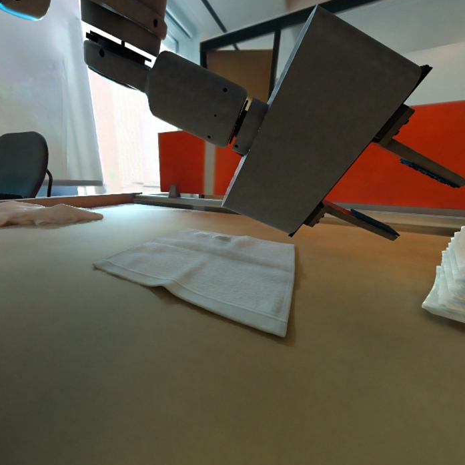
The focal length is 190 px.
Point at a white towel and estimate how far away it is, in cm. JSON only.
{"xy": [255, 272], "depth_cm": 29.4}
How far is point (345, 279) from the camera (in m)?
0.29
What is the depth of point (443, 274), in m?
0.25
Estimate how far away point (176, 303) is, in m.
0.22
